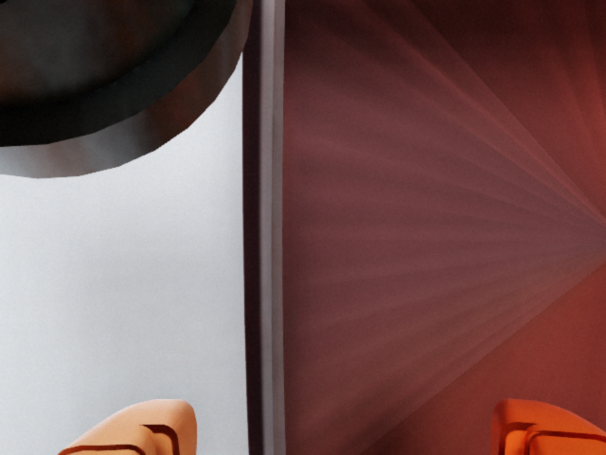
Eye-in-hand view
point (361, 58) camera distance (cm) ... 10.9
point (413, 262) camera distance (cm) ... 12.0
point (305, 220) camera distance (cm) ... 11.8
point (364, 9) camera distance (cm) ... 10.7
